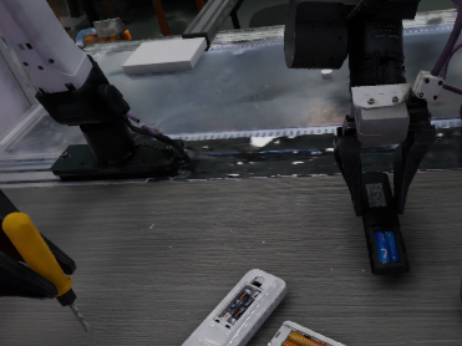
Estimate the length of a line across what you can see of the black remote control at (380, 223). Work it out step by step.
Physical size: about 3.9 cm
Edge pixels: (363, 228), (398, 219)
Apparent size = sqrt((398 - 363)^2 + (228 - 219)^2) = 36 px
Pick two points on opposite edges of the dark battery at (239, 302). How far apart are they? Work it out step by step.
Physical size: about 4.0 cm
Edge pixels: (224, 319), (250, 290)
Apparent size = sqrt((250 - 224)^2 + (319 - 290)^2) = 39 px
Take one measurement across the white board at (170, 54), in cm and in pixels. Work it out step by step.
Physical size: about 16.4 cm
Edge pixels: (127, 59), (202, 52)
Apparent size = sqrt((202 - 127)^2 + (59 - 52)^2) = 75 px
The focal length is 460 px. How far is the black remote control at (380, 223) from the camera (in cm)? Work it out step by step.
Depth = focal length * physical size / apparent size = 460 * 3.9 / 36 = 49.8 cm
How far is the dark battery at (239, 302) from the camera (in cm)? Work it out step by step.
Depth = focal length * physical size / apparent size = 460 * 4.0 / 39 = 47.2 cm
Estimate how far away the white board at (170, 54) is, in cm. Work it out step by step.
Depth = focal length * physical size / apparent size = 460 * 16.4 / 75 = 100.6 cm
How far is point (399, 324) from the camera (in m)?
0.445
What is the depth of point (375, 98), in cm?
38.9
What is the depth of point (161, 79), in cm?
95.6
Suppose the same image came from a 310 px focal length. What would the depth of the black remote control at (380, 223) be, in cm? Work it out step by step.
Depth = focal length * physical size / apparent size = 310 * 3.9 / 36 = 33.6 cm
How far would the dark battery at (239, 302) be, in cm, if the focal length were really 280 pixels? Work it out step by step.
Depth = focal length * physical size / apparent size = 280 * 4.0 / 39 = 28.7 cm
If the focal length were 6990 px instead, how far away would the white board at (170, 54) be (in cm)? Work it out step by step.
Depth = focal length * physical size / apparent size = 6990 * 16.4 / 75 = 1528.5 cm
